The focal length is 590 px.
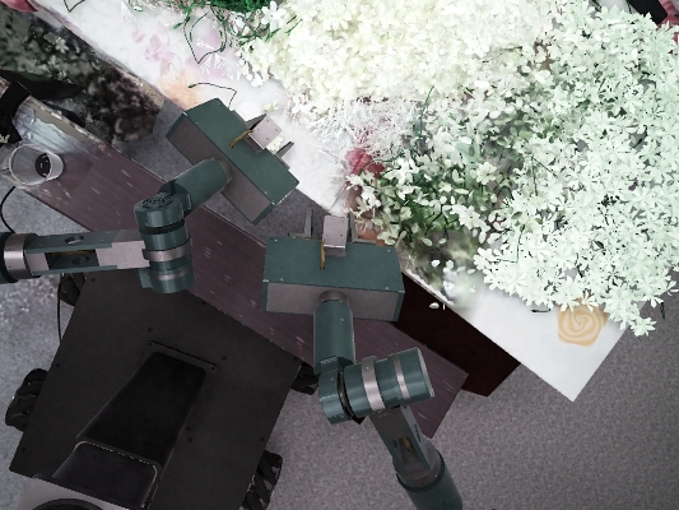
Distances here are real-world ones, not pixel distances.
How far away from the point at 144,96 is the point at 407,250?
1.035 m

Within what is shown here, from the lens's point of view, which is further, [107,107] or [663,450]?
[663,450]

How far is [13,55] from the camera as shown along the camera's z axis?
1.552 metres

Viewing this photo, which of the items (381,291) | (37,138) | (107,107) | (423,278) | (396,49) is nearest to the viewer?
(381,291)

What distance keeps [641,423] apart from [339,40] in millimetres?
1622

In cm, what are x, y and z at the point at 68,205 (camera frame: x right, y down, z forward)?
(-51.1, -9.2, 112.0)

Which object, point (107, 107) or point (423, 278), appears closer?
point (423, 278)

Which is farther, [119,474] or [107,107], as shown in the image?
[107,107]

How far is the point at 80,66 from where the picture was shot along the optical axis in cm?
157.6

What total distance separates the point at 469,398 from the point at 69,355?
1119 mm

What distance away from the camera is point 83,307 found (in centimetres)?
139.8

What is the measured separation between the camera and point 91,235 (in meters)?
0.610

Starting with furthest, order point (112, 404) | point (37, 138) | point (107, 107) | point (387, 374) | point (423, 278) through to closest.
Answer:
point (107, 107), point (37, 138), point (112, 404), point (423, 278), point (387, 374)

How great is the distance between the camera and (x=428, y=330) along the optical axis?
1.251m

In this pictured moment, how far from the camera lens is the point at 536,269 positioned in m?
0.902

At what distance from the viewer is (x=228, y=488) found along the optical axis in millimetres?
1466

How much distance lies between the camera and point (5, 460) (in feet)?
5.472

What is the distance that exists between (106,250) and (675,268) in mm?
783

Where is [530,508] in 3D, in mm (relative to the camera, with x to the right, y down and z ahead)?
(598, 791, 1835)

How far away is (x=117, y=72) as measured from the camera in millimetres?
1588

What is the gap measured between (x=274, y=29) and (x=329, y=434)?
126.6 centimetres

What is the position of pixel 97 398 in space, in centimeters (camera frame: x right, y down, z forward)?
(-57.7, 34.2, 141.7)

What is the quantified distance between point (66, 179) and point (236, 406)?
26.17 inches
